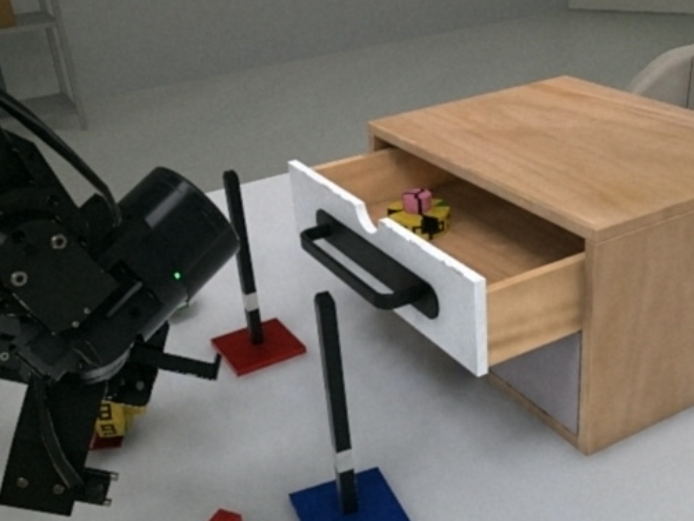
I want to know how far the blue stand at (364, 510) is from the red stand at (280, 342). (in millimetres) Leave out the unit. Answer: 274
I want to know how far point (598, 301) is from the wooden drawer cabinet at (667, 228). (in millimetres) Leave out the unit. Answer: 78
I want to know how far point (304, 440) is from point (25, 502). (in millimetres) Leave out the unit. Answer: 291
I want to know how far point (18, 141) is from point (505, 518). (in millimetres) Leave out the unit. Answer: 450
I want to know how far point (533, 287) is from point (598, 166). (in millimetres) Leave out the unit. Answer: 162
